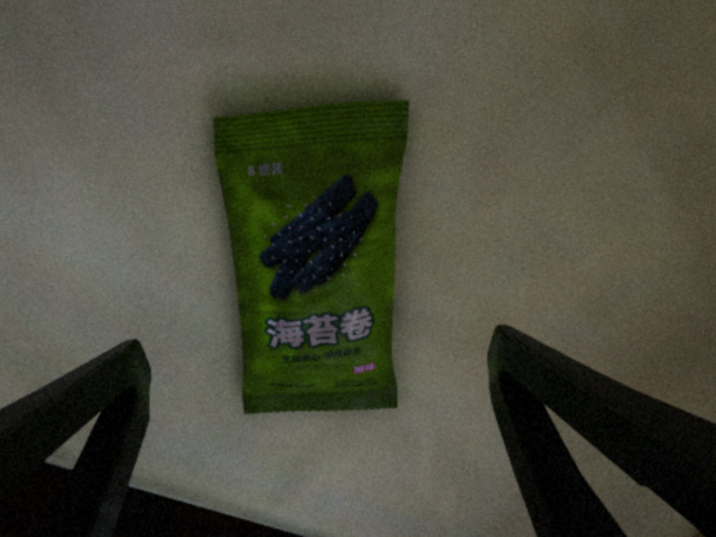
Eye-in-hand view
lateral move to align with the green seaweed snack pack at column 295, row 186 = 0.008 m left.
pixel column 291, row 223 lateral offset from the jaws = 0.010 m left.
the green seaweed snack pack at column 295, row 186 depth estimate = 0.139 m.
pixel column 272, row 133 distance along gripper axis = 0.075 m.
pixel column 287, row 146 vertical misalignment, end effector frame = 0.038 m up.
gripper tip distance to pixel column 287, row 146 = 0.084 m.
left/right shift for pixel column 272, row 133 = 0.016 m left.
